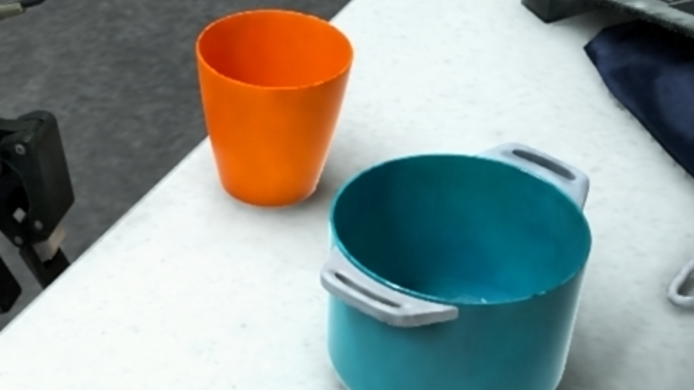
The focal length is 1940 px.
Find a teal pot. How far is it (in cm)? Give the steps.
Location: (447, 341)
Edges: (323, 287), (581, 287)
Span in the image = 581 - 323 = 258 px
True span ≈ 11.1 cm
Depth = focal length · true span / span in the image = 1940 · 11.1 / 258 = 83.5 cm
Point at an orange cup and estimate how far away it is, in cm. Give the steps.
Location: (293, 58)
Edges: (274, 10), (274, 206)
Span in the image = 206 - 10 = 196 px
True span ≈ 10.1 cm
Depth = focal length · true span / span in the image = 1940 · 10.1 / 196 = 100.0 cm
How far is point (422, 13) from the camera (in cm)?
116.2
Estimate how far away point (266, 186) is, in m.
0.979
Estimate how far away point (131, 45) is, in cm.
286.9
